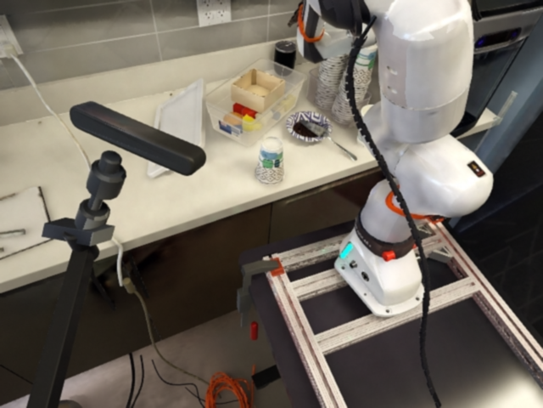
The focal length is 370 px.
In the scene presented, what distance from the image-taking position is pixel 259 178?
1.088m

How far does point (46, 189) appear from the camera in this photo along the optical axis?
3.405 ft

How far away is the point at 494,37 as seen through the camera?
98.0cm

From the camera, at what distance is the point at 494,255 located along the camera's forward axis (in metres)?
2.023

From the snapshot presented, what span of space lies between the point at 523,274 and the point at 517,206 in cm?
48.8

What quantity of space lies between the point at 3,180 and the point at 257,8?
3.173ft

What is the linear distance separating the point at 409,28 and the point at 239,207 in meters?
0.732

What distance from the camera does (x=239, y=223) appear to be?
3.775ft

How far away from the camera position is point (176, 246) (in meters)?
1.096

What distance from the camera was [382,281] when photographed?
782mm

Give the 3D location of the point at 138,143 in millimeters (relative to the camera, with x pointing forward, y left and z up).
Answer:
(433, 154, 71)

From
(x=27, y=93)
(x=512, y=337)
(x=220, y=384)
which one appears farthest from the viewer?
(x=220, y=384)

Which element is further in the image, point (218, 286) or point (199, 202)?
point (218, 286)

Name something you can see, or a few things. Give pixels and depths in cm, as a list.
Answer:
- beige box (263, 93): 129.5 cm
- clear plastic bin (224, 126): 117.7 cm
- patterned paper bowl (295, 119): 125.1 cm

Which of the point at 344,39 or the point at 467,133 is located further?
the point at 467,133

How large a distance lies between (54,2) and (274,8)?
2.265ft

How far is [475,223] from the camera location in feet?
7.080

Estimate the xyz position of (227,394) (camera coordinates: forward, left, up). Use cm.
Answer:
(151.7, 17.8, -77.6)
